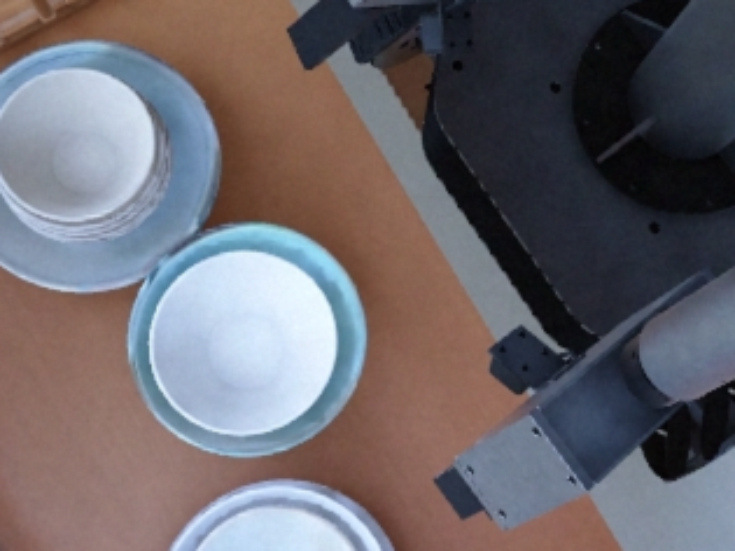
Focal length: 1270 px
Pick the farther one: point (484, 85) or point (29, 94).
point (484, 85)
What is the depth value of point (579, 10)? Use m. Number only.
1.38
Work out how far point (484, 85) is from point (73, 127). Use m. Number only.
0.62
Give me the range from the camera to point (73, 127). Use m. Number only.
0.85
